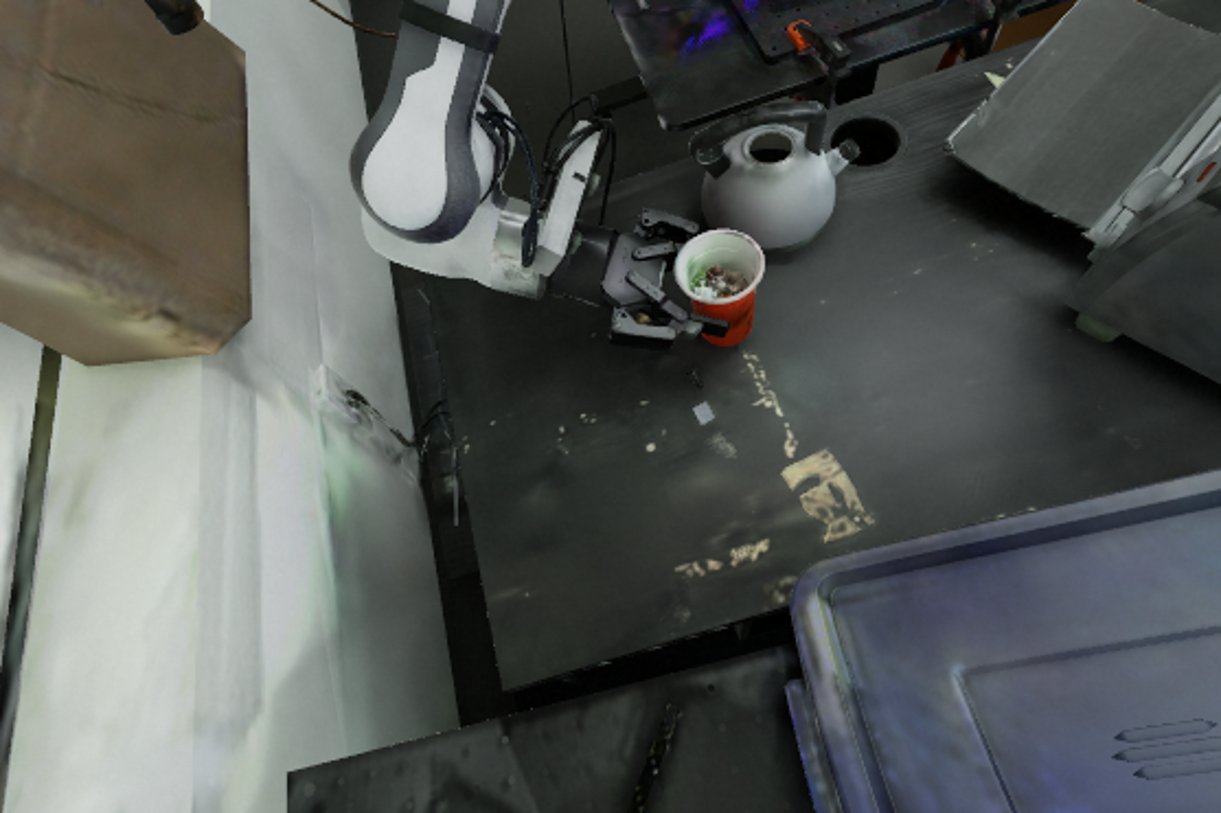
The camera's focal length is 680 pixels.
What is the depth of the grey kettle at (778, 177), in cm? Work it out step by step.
Real size ~ 14.4 cm
Edges: (701, 194), (847, 163)
Size in the image = sqrt((847 - 701)**2 + (194 - 163)**2) = 149 px
Distance from the camera = focal length * real size / size in the image = 680 * 14.4 / 149 = 65.7 cm
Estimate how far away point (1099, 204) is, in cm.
63.1
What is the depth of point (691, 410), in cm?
65.7
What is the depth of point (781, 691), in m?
0.470
